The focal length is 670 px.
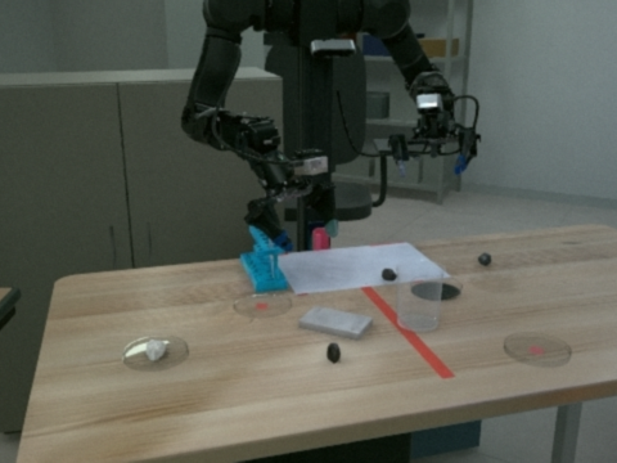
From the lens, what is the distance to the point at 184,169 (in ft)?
6.12

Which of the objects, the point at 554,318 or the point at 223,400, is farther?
the point at 554,318

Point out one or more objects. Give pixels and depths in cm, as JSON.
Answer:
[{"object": "light grey rectangular block", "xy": [328, 318], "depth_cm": 104.3}, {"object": "clear petri dish", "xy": [271, 306], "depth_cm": 111.1}, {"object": "clear plastic beaker", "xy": [415, 297], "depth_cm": 100.7}]

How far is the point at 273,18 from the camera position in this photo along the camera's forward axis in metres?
1.26

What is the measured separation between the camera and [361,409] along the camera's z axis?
32.48 inches

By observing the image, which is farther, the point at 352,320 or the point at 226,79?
the point at 226,79

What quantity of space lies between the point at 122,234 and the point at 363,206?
111.6cm

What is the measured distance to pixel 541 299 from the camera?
1.15 meters

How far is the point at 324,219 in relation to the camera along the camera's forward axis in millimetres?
1124

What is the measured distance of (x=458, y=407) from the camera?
0.83 m

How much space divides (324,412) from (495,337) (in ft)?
1.08

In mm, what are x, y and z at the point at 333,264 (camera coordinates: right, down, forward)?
(49, 64, 1306)

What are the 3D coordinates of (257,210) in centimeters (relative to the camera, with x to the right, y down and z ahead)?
(-7.8, -3.3, 102.3)

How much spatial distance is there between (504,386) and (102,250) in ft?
4.30

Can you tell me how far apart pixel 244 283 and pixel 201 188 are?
0.74m

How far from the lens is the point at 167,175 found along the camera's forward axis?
1.86 m

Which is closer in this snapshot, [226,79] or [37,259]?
[226,79]

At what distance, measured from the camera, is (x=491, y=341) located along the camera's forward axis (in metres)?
1.00
